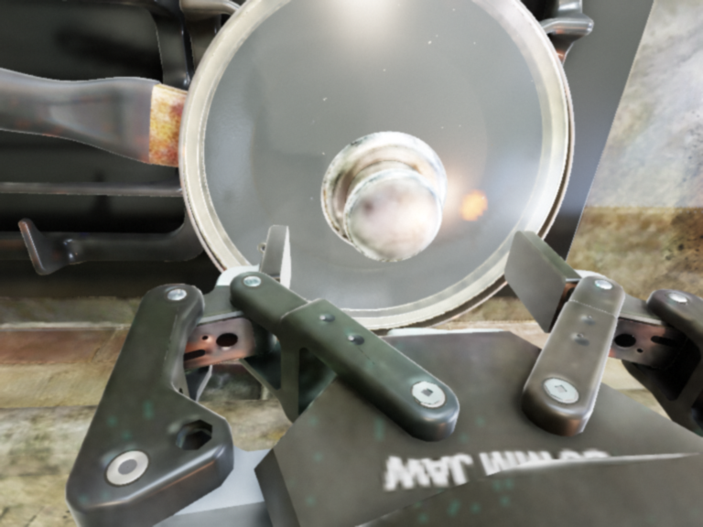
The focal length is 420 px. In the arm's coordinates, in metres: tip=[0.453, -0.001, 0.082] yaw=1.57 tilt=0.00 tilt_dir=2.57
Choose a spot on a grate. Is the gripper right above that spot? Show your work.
Grate: pixel (16, 243)
Spot straight below the gripper: (394, 230)
Offset right in the image ≈ -0.240 m
Offset up in the image ≈ -0.071 m
Image right, in the arm's axes = (cos(yaw), sin(yaw)) = (cos(1.57), sin(1.57)) = (0.001, 1.000)
Image up, in the arm's axes = (-sin(yaw), cos(yaw)) = (-1.000, 0.001)
Move = offset right × image right + offset up × image up = -0.240 × (0.001, 1.000) + (-0.071) × (-1.000, 0.001) = (0.071, -0.240) m
New position = tip + move = (0.453, -0.001) + (0.071, -0.240) = (0.524, -0.241) m
Length of the move = √(0.071² + (-0.240)²) = 0.250 m
Lined up (within 0.02 m)? 0.250 ≥ 0.02, so no
